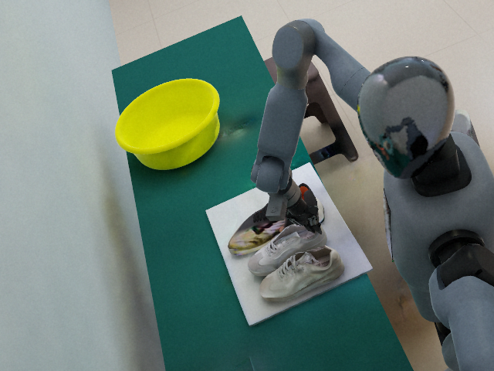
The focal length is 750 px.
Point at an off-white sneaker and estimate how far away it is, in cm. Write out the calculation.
Location: (292, 282)
Opposite edges: (259, 292), (339, 255)
Apparent span = sqrt((339 - 259)^2 + (292 - 255)^2) = 88 px
Real span ≈ 24.3 cm
Distance = focal length * real span / apparent span = 750 * 24.3 / 88 = 207.1 cm
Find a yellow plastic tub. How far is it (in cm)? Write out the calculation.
Location: (171, 117)
Opposite edges: (123, 149), (219, 101)
Apparent span = sqrt((219 - 123)^2 + (149 - 101)^2) = 107 px
Real span ≈ 37.1 cm
Distance = focal length * real span / apparent span = 750 * 37.1 / 107 = 260.0 cm
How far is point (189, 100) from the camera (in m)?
2.837
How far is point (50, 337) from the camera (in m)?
1.773
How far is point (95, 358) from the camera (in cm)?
202.8
